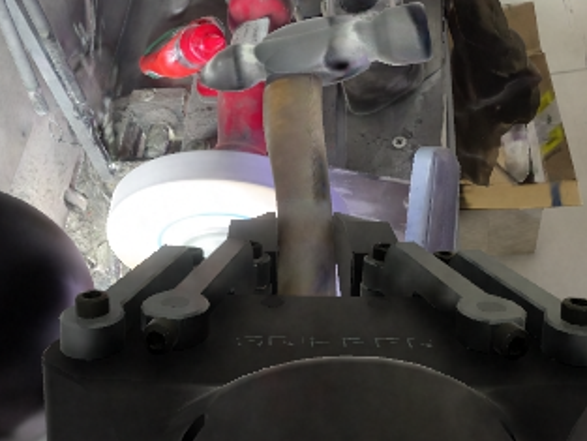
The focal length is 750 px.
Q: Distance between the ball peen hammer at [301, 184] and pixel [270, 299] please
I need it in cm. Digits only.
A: 9.5
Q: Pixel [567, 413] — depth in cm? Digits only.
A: 11.0
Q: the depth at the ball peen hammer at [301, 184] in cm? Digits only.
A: 23.4
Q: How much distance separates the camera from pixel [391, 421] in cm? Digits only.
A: 8.0
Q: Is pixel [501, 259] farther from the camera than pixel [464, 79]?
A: yes
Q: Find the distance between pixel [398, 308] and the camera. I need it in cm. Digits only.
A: 14.0
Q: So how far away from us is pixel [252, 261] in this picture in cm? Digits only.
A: 15.9
